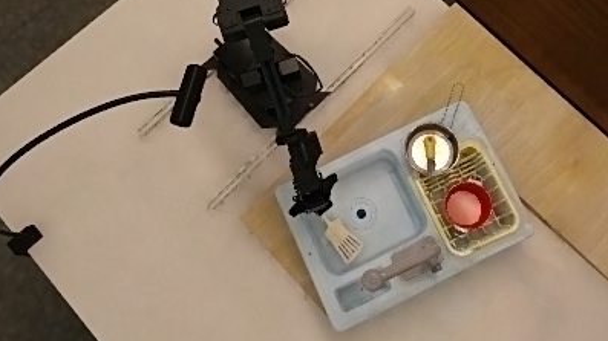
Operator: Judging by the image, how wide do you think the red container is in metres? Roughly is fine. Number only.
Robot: 0.09
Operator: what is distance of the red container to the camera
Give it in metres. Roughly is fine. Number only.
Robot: 1.18
